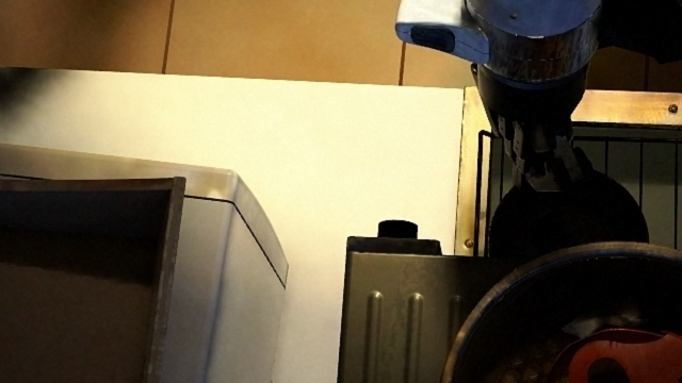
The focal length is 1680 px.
**camera to the spot at 678,363 longer than camera to the spot at 292,202?**
Nope

**Where along the depth axis is the spot at 201,287, counting from the camera (cm)?**
114.5 cm

**does the camera sit more than 60 cm from the spot at 342,361**
Yep

